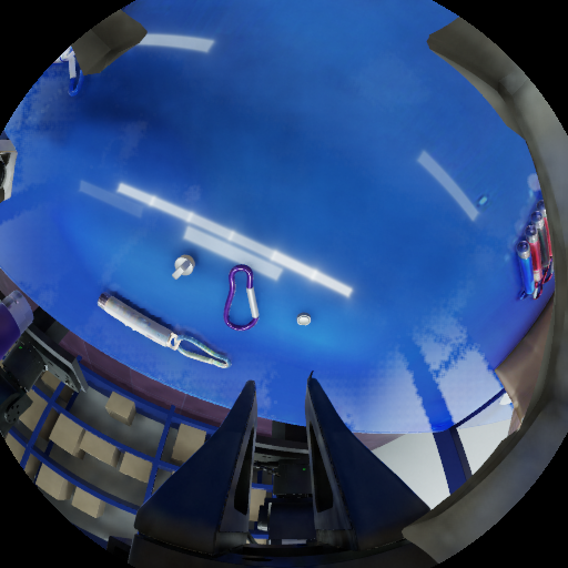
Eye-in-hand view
| estimated 3D distance, the silver end cap at (184,266) to the white keychain flashlight at (162,336) | 6 centimeters |
| the purple carabiner clip at (232,279) to the point at (269,302) straight line | 3 centimeters |
| the white keychain flashlight at (162,336) vs the point at (212,160) nearer | The point at (212,160) |
| more distant: the point at (409,274) or the point at (284,164) | The point at (409,274) |
| the silver end cap at (184,266) depth | 10 centimeters |
| spatial distance the point at (516,226) to the point at (212,160) | 21 centimeters |
| sensor-to-purple carabiner clip at (232,279) distance | 12 centimeters |
| the point at (409,274) → the point at (379,166) length | 7 centimeters |
